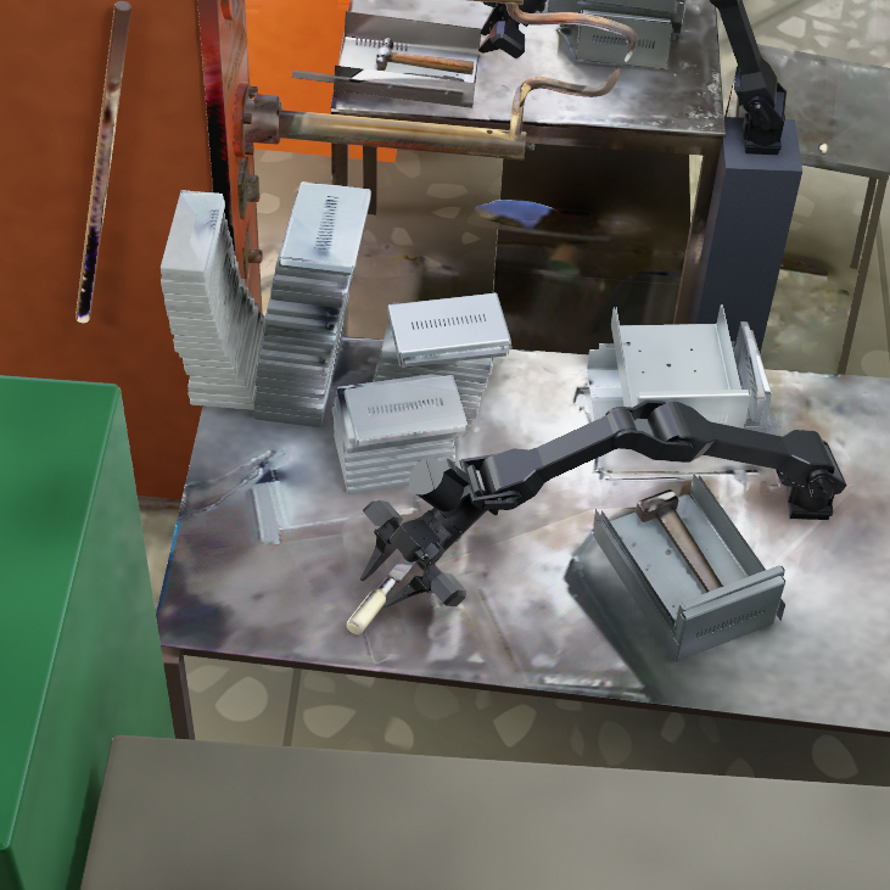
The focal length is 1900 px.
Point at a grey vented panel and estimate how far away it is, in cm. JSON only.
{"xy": [402, 323], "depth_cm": 291.5}
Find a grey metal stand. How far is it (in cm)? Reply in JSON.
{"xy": [838, 115], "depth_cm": 388.4}
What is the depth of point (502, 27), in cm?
327.4
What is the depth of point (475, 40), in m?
3.561
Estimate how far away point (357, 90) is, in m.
3.454
